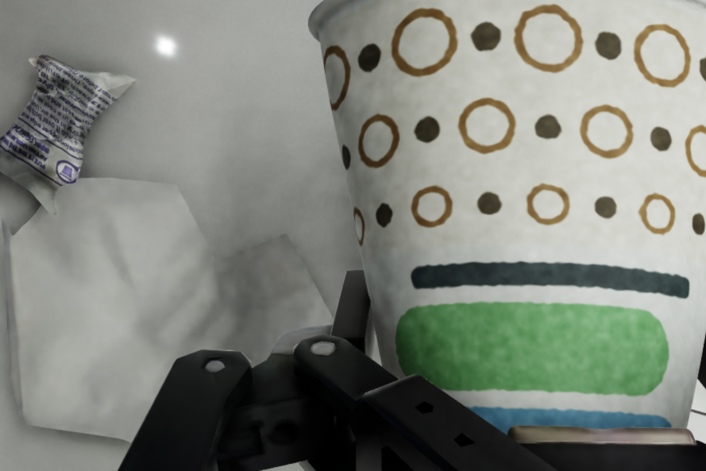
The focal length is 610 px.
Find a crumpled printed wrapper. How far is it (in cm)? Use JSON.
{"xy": [28, 160], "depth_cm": 21.8}
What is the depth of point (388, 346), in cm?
13.2
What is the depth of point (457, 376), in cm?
12.1
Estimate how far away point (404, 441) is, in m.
0.087
